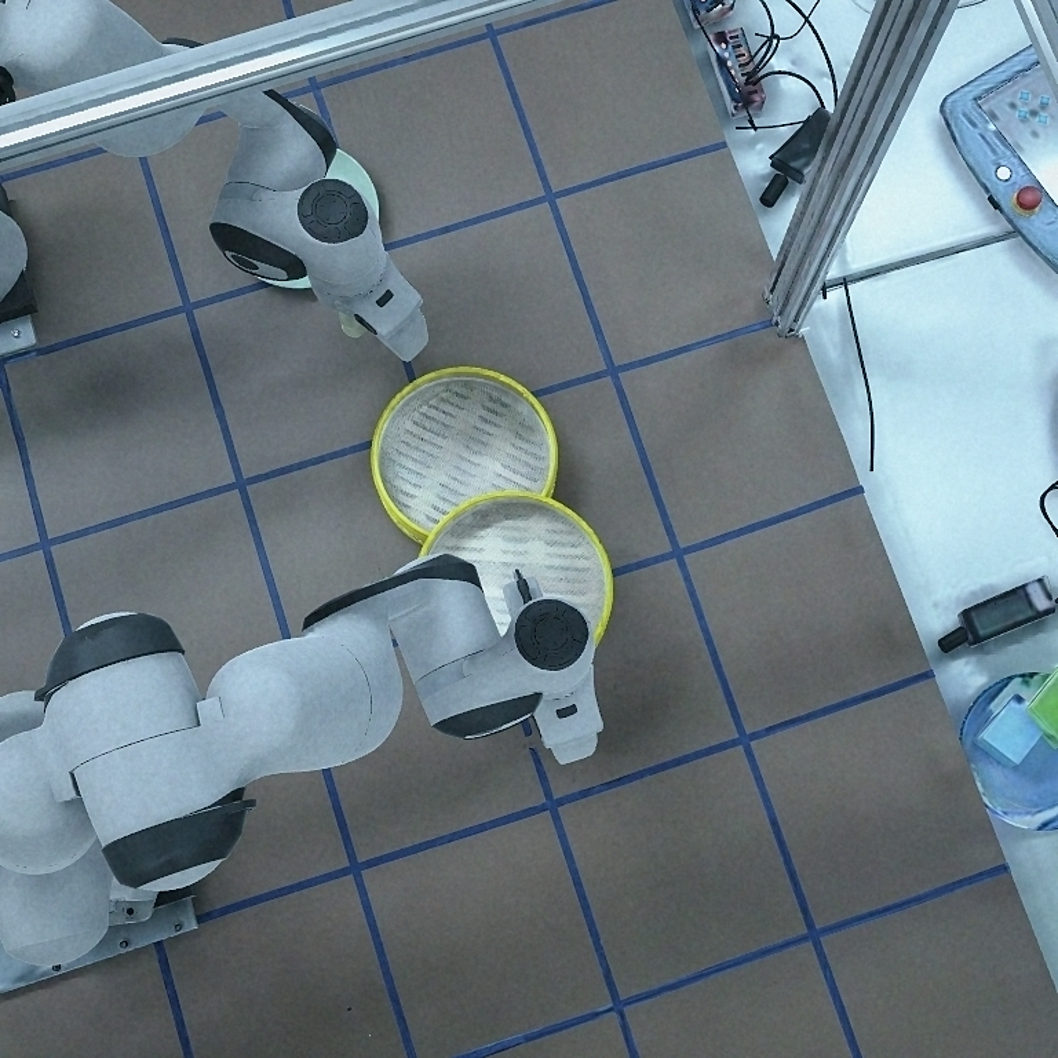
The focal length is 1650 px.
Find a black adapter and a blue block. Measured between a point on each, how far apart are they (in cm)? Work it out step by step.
Black adapter: at (1017, 601), depth ~ 203.8 cm
Blue block: at (1010, 736), depth ~ 192.4 cm
Offset in the image plane ~ 15.8 cm
Depth offset = 203.8 - 192.4 = 11.4 cm
Straight-line distance = sqrt(offset in the image plane**2 + depth offset**2) = sqrt(15.8**2 + 11.4**2) = 19.5 cm
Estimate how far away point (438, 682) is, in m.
1.56
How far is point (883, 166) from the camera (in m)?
2.20
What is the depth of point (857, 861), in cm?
191.4
